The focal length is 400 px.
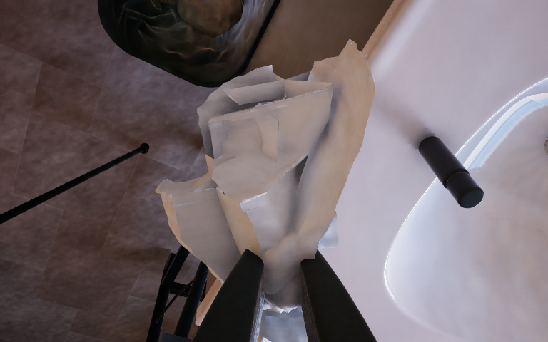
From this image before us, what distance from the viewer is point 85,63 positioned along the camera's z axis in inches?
39.73

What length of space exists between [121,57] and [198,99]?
0.712 ft

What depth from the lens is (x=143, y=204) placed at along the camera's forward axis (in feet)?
4.127

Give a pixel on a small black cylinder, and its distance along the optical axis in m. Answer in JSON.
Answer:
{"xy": [457, 187], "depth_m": 0.237}

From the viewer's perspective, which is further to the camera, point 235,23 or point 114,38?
point 235,23

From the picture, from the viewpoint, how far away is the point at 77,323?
1.551 metres

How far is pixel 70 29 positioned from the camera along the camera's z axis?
0.964 meters

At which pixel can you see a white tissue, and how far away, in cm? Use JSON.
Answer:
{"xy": [267, 211], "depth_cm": 12.5}

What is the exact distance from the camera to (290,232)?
0.421ft

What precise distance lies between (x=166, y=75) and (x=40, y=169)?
1.629 feet

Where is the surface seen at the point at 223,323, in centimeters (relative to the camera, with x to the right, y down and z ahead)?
(-1.3, 4.1, 10.6)

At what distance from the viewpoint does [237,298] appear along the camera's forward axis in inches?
4.47

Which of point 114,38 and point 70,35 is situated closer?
point 114,38

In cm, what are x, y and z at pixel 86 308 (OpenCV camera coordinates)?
(-71.4, 52.6, 150.9)

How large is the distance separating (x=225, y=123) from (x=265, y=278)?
2.09 inches

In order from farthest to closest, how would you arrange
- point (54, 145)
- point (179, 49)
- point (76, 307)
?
point (76, 307) → point (54, 145) → point (179, 49)

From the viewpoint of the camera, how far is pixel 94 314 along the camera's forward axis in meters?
1.528

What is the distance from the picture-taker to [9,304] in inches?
58.10

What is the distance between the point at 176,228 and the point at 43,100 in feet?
3.627
